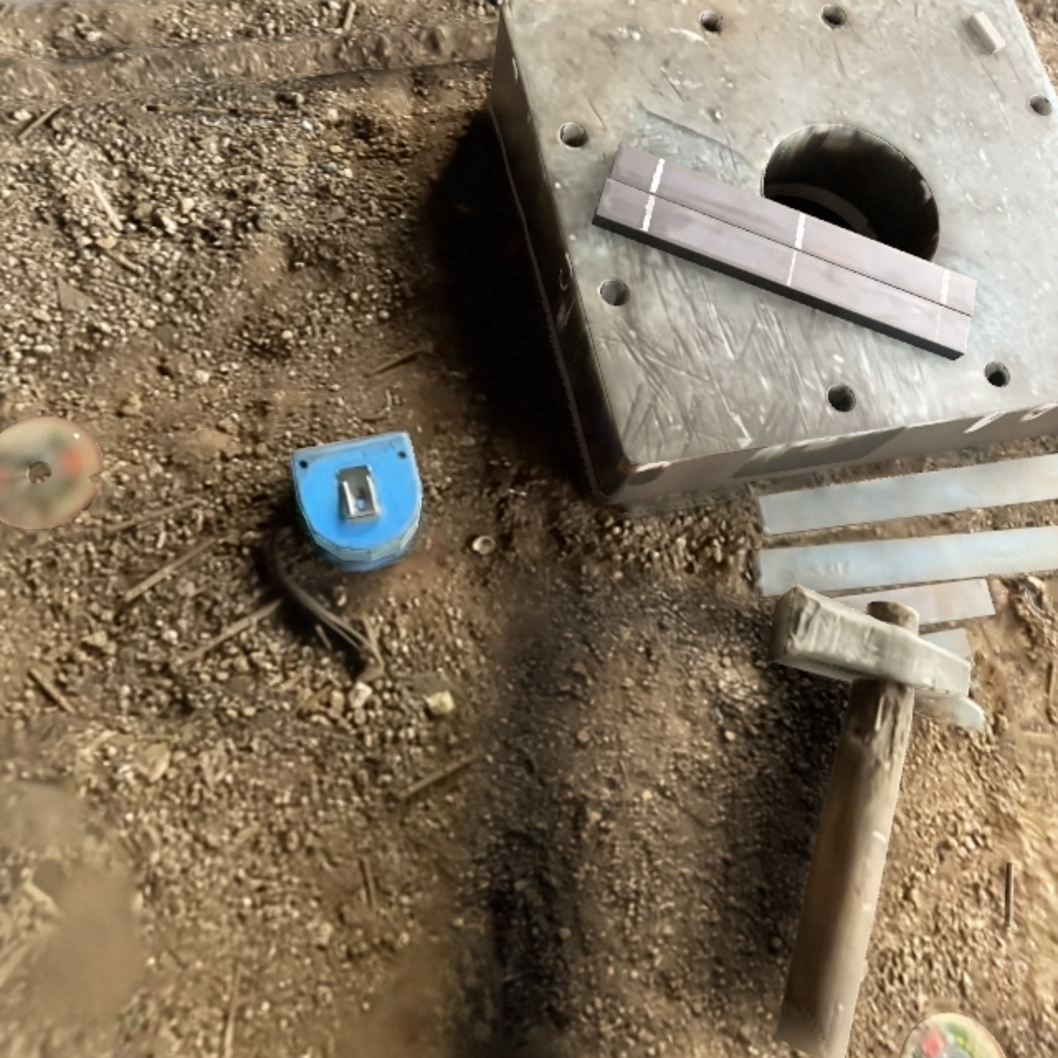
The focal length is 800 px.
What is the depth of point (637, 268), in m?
0.418
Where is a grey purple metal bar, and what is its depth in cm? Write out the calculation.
Position in the image: (830, 291)
Edges: (598, 200), (966, 342)
Span in pixels = sqrt((966 - 598)^2 + (342 - 200)^2) = 394 px
Physical span: about 21.3 cm
Distance = focal length * physical span / span in pixels = 800 * 21.3 / 394 = 43.2 cm
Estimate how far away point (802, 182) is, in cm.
51.9
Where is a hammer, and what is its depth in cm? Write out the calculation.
Position in the image: (827, 919)
Edges: (804, 1052), (879, 600)
Span in pixels = sqrt((879 - 804)^2 + (1052 - 600)^2) = 458 px
Physical span: about 22.1 cm
Distance = focal length * physical span / span in pixels = 800 * 22.1 / 458 = 38.6 cm
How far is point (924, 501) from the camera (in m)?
0.486
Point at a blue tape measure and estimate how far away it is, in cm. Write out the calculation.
Position in the image: (357, 514)
Edges: (349, 439), (371, 561)
Span in pixels = sqrt((371 - 349)^2 + (561 - 439)^2) = 124 px
Physical span: about 6.3 cm
Distance = focal length * physical span / span in pixels = 800 * 6.3 / 124 = 40.6 cm
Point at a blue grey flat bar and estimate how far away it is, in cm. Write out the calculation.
Position in the image: (1019, 549)
Edges: (905, 537), (909, 583)
Span in pixels = sqrt((909 - 905)^2 + (583 - 537)^2) = 46 px
Physical span: about 2.8 cm
Distance = focal length * physical span / span in pixels = 800 * 2.8 / 46 = 48.7 cm
